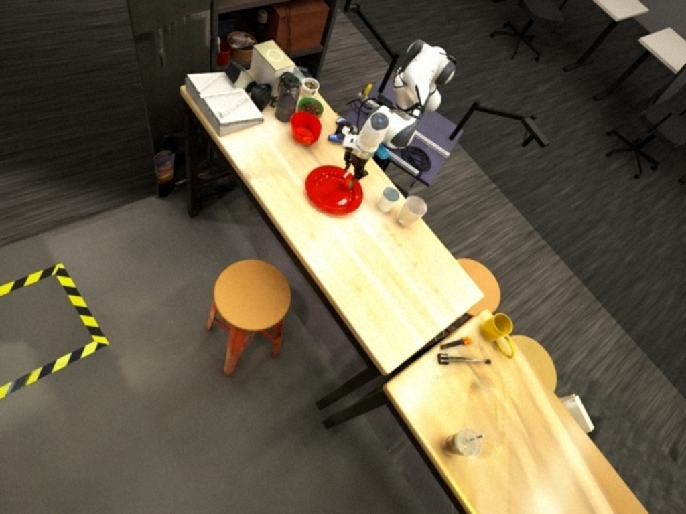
In this image, is the curved block at <240, 81> over 3.2 m away from the camera? Write 1 for yes and 0 for no. Answer: 0
Calculate the distance from the curved block at <240, 81> to the tall white cup at <415, 211>. I need it in m. Digits only. Answer: 0.97
Taking depth into account, what's the distance between the red plate at <323, 179> and the white printed pages at <251, 115>? I need it in m. Digits only. Answer: 0.42
How far apart, point to point, are the small white cup at <389, 193> and the surface at <85, 328>? I need it in m. Digits only. Answer: 1.74
What depth would a depth sensor at the camera report for the tall white cup at <415, 211>? I need it in m. Digits only. Answer: 1.86
Estimate the distance from the camera to the white printed pages at <251, 115>. I need it in m. Digits only. Answer: 1.84
What's the distance to the small white cup at <389, 193> from the camera position? I need it in m. Digits only. Answer: 1.85
